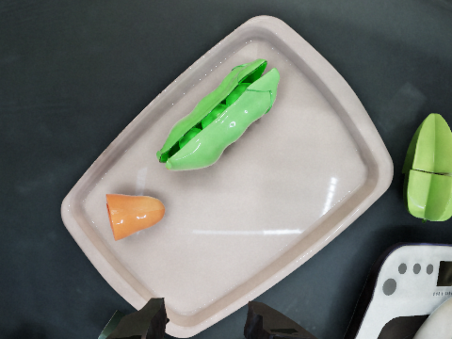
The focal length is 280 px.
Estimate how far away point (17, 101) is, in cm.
20.0
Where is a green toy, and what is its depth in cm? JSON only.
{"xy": [428, 195], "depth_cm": 14.6}
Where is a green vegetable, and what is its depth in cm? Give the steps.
Location: (215, 131)
Edges: (176, 170), (279, 74)
Size in the image = √((279 − 176)² + (170 − 74)²) = 141 px
True size ≈ 8.4 cm
Depth = focal length × true size ÷ size in the image = 280 × 8.4 ÷ 141 = 16.7 cm
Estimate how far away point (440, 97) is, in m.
0.161
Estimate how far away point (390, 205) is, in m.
0.184
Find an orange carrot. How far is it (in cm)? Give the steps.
Location: (120, 208)
Edges: (108, 218), (164, 206)
Size in the image = √((164 − 108)² + (218 − 206)²) = 57 px
True size ≈ 3.9 cm
Depth = focal length × true size ÷ size in the image = 280 × 3.9 ÷ 57 = 19.2 cm
